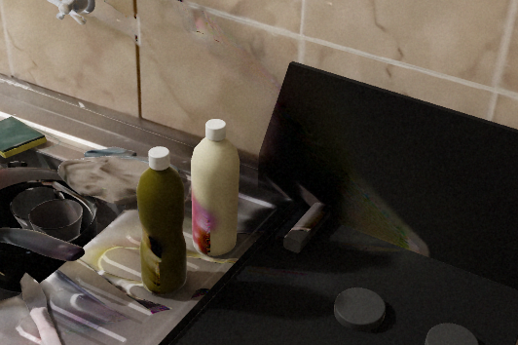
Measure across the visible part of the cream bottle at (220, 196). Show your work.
Actual span ≈ 7.6 cm
Endpoints: (192, 196), (238, 196)
Span in pixels = 238 − 192 = 46 px
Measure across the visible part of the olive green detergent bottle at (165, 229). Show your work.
Actual span ≈ 6.1 cm
Endpoints: (142, 231), (183, 229)
Span in pixels = √((183 − 142)² + (231 − 229)²) = 41 px
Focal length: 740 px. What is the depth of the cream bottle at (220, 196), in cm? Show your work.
Depth = focal length × actual span / span in pixels = 740 × 7.6 / 46 = 122.3 cm
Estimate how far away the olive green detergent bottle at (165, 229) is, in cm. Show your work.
Depth = focal length × actual span / span in pixels = 740 × 6.1 / 41 = 110.1 cm
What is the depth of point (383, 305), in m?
1.210
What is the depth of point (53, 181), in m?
1.407
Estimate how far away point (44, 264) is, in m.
1.261
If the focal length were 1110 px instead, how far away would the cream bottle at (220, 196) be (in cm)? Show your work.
Depth = focal length × actual span / span in pixels = 1110 × 7.6 / 46 = 183.4 cm
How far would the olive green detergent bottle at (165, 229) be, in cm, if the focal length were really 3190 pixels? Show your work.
Depth = focal length × actual span / span in pixels = 3190 × 6.1 / 41 = 474.6 cm
